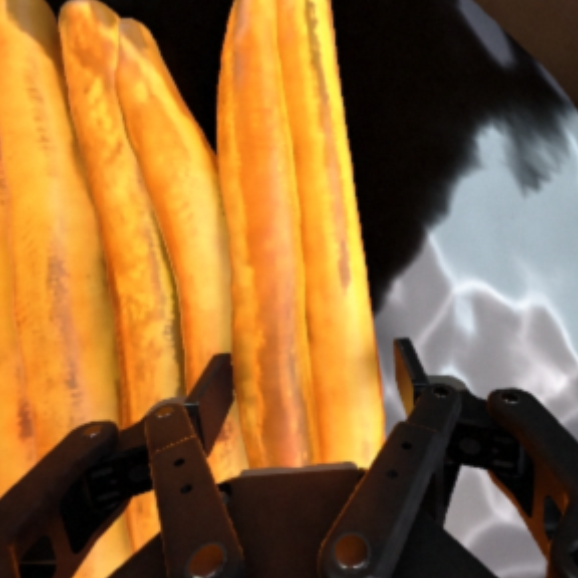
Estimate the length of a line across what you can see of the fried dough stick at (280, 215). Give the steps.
Actual size ≈ 5.7 cm
Endpoints: (227, 223), (356, 205)
Size in the image = √((356 − 227)² + (223 − 205)²) = 130 px
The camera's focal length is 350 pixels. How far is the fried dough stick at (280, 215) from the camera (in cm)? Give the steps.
Distance = focal length × actual size ÷ size in the image = 350 × 5.7 ÷ 130 = 15.3 cm
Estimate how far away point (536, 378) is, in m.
0.171
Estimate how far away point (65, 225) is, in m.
0.146
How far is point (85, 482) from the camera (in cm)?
9.9
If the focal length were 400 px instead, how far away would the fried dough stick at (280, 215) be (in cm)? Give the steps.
Distance = focal length × actual size ÷ size in the image = 400 × 5.7 ÷ 130 = 17.5 cm
